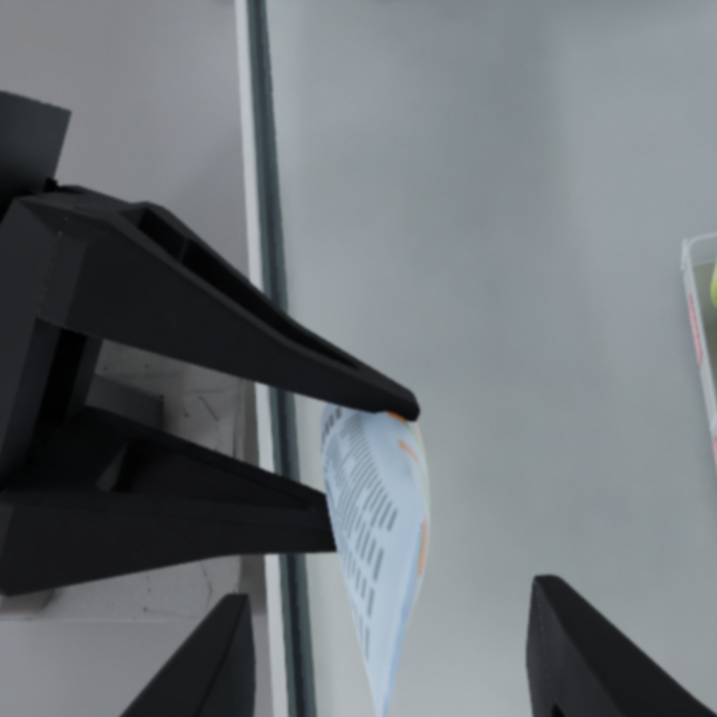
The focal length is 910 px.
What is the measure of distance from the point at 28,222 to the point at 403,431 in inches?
3.06

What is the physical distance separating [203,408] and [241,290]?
42.47 inches

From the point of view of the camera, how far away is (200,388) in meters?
1.276

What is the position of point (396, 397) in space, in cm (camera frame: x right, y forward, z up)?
(0.8, 18.8, -0.8)

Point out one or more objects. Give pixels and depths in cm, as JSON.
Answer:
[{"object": "small light blue tube", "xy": [387, 508], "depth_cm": 13.8}]

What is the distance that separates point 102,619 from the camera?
1.228m

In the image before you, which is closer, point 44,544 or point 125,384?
point 44,544

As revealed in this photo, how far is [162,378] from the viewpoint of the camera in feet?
4.249

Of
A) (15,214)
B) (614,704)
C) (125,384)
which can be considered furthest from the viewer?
(125,384)

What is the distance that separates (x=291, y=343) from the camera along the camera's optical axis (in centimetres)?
18.2

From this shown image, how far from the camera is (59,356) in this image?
20.4 centimetres

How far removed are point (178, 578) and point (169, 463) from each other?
1058 millimetres

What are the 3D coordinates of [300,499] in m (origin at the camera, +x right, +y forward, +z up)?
(-0.013, 0.202, -0.031)

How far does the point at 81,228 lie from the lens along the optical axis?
15.6cm

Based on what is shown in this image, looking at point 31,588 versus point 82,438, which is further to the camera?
point 82,438

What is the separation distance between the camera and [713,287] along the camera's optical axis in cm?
35.1

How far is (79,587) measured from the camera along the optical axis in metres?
1.248
